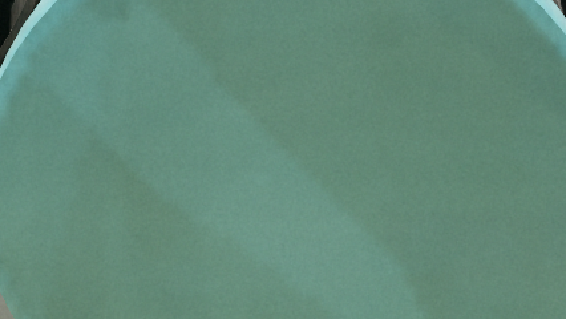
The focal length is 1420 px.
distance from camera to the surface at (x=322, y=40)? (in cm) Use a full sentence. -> Looking through the camera, the surface at (x=322, y=40) is about 9.5 cm away.
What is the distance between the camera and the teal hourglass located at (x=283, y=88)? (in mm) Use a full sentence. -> Seen from the camera, the teal hourglass located at (x=283, y=88) lies at a depth of 96 mm.
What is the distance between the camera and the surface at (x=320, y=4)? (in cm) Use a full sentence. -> The surface at (x=320, y=4) sits 9.3 cm from the camera.
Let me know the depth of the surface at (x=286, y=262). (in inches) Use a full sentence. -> The surface at (x=286, y=262) is at a depth of 4.0 in.
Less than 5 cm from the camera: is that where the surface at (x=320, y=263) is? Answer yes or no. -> no
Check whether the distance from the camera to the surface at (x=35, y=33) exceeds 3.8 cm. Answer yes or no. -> yes
